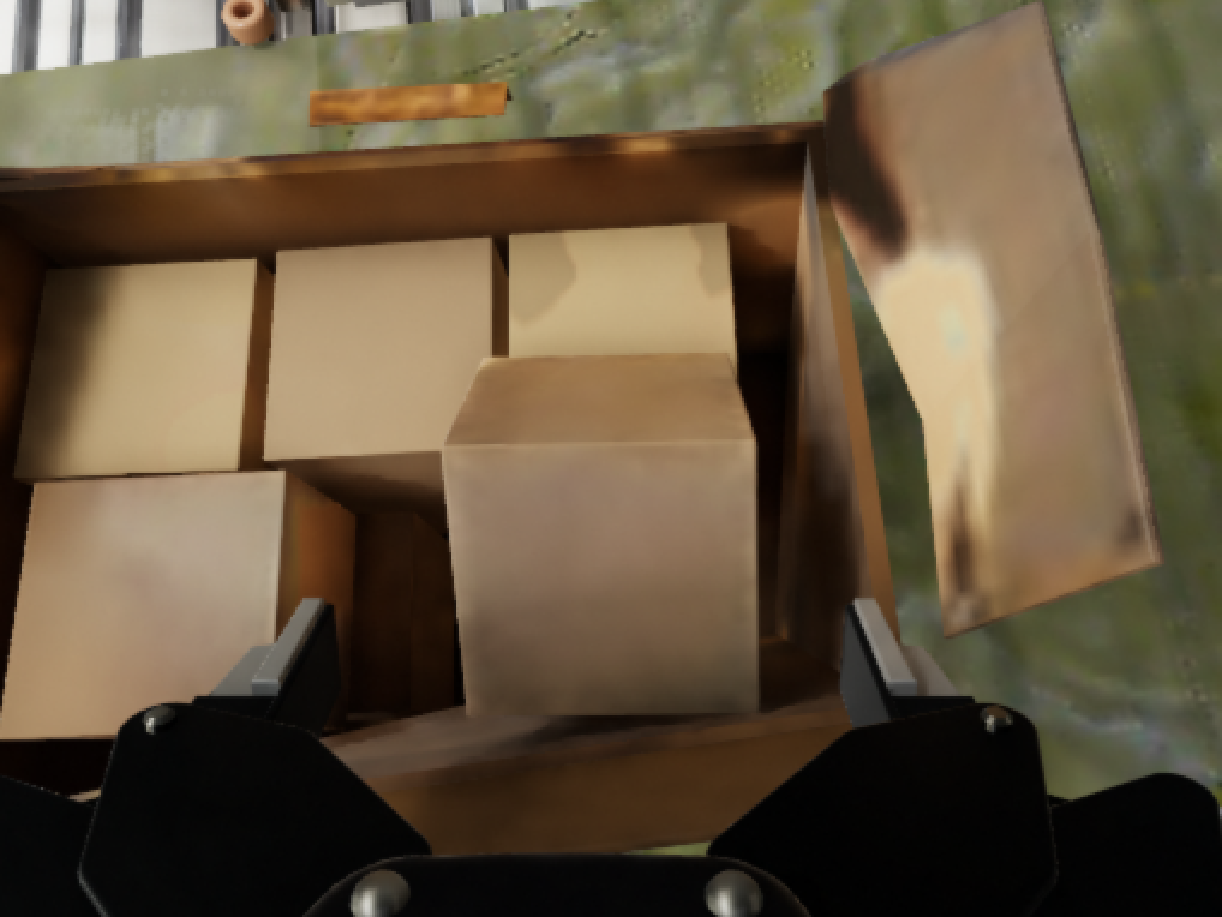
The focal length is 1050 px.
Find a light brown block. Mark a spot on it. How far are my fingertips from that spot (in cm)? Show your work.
Where the fingertips would meet: pixel (592, 605), depth: about 19.3 cm
Light brown block: pixel (553, 555), depth: about 19.5 cm
Forward = object depth - fingertip depth = 19.5 - 19.3 = 0.2 cm
Right of the fingertips: about -0.7 cm
Down from the fingertips: about -0.9 cm
Distance = sqrt(forward^2 + right^2 + down^2) = sqrt(0.2^2 + (-0.7)^2 + (-0.9)^2) = 1.2 cm
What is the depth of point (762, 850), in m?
0.114
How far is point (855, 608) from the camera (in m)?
0.176
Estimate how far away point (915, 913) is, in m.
0.106
